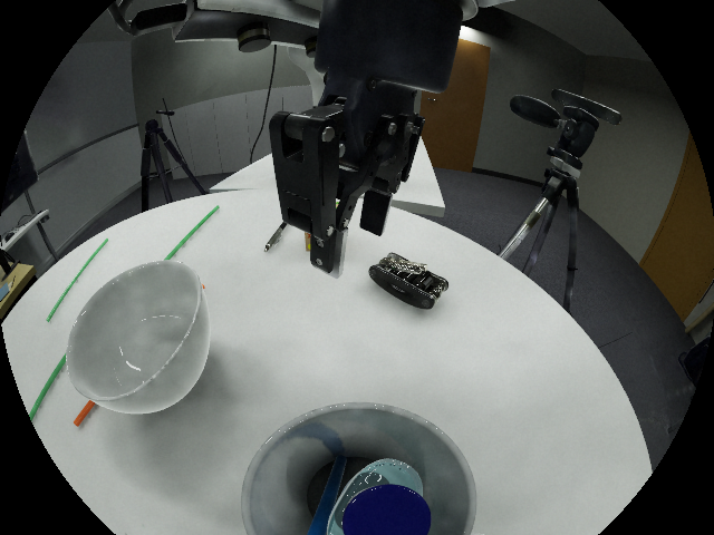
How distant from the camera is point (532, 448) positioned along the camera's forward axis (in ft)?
0.448

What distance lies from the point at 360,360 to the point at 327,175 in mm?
176

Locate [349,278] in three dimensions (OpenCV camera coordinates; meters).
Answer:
(-0.009, 0.013, 0.306)

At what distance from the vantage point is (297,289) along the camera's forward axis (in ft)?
0.942

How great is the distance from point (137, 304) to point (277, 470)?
0.229 m

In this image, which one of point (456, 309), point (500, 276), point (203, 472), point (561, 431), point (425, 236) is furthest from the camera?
point (425, 236)

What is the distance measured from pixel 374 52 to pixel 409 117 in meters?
0.057

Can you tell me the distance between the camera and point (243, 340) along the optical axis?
22.5 cm

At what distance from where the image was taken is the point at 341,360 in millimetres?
217

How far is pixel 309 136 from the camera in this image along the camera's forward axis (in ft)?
0.253

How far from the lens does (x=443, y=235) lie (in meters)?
0.397

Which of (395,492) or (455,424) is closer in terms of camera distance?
(395,492)

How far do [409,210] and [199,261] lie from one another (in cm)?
42.0

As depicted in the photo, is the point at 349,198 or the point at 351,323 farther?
the point at 351,323

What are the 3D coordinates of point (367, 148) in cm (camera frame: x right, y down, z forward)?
(0.5, -5.9, 11.4)

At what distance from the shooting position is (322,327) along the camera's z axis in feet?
0.808

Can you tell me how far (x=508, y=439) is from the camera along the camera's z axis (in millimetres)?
149
